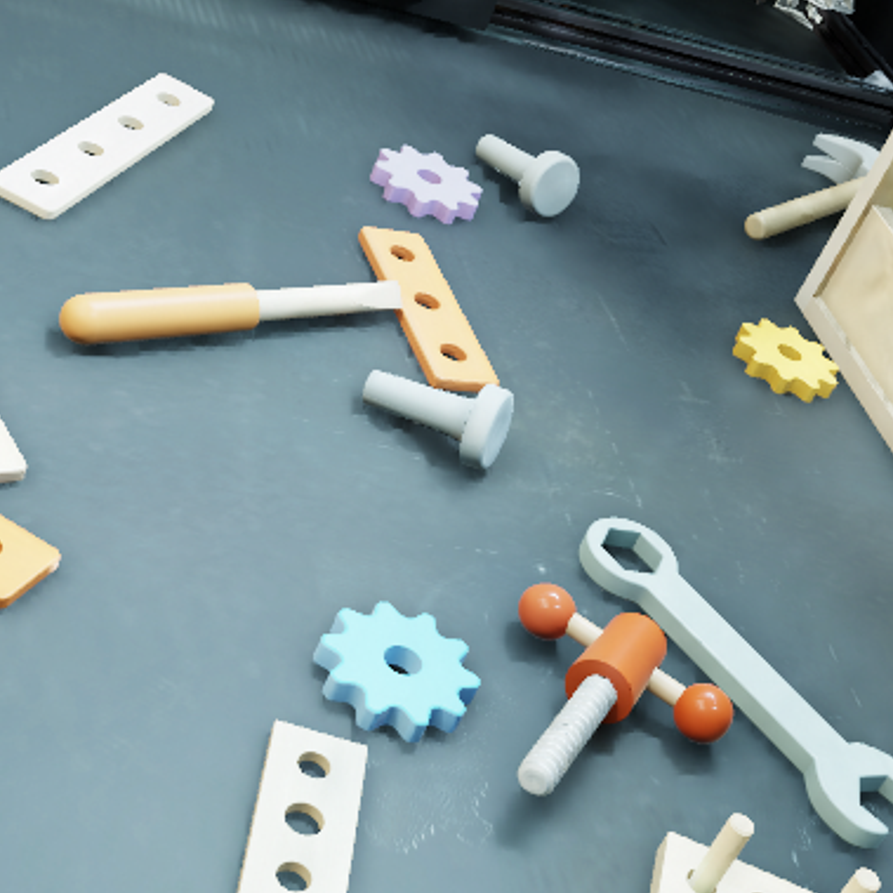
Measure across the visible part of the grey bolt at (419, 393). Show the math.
True size ≈ 5.9 cm
Edges: (372, 370), (506, 437)
Size in pixels = √((506 − 372)² + (437 − 370)²) = 150 px
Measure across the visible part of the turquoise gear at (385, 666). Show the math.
True size ≈ 5.2 cm
Edges: (326, 634), (466, 710)
Size in pixels = √((466 − 326)² + (710 − 634)²) = 159 px
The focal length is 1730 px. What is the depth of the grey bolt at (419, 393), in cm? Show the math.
Depth = focal length × true size / size in pixels = 1730 × 5.9 / 150 = 68.0 cm
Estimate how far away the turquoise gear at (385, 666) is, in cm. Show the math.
Depth = focal length × true size / size in pixels = 1730 × 5.2 / 159 = 56.6 cm
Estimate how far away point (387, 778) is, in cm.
53.8
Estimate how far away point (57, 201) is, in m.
0.705
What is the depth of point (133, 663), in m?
0.533
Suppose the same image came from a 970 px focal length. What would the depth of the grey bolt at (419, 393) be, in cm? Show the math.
Depth = focal length × true size / size in pixels = 970 × 5.9 / 150 = 38.2 cm
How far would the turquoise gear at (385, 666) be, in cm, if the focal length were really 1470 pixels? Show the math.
Depth = focal length × true size / size in pixels = 1470 × 5.2 / 159 = 48.1 cm
